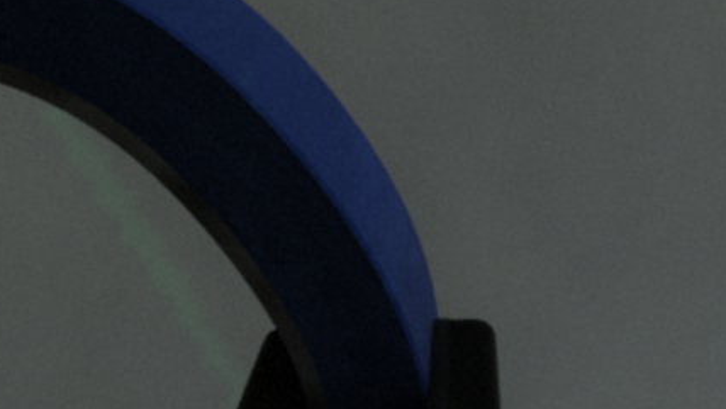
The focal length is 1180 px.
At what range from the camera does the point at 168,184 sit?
0.096 metres

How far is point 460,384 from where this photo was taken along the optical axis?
10.2cm

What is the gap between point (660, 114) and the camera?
194mm

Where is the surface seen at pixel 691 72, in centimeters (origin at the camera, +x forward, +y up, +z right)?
(19.2, 2.2, 5.4)

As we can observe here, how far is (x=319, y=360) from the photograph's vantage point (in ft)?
0.327

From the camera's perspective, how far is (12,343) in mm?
217

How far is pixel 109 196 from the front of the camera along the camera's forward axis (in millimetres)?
207

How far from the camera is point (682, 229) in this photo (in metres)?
0.200

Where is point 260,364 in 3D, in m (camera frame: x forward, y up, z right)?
(0.110, -0.015, -0.009)

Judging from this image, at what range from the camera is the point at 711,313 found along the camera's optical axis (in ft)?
0.668

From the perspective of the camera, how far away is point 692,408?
209mm
